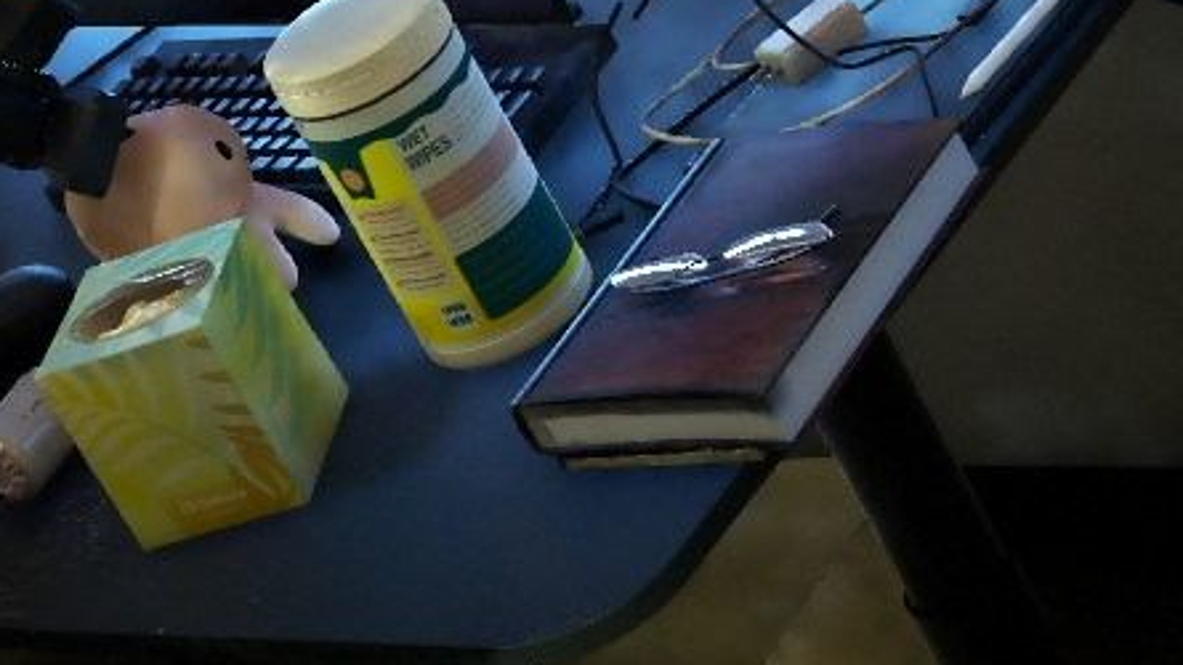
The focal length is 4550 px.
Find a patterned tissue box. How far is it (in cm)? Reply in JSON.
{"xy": [198, 424], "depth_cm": 257.7}
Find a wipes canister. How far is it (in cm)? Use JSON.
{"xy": [405, 203], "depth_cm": 257.0}
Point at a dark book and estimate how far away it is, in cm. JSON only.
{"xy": [777, 365], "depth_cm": 236.4}
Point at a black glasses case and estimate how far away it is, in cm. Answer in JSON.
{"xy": [9, 312], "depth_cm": 290.5}
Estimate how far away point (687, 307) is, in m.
2.45
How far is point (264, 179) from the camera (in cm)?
293.1
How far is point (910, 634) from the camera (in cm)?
286.4
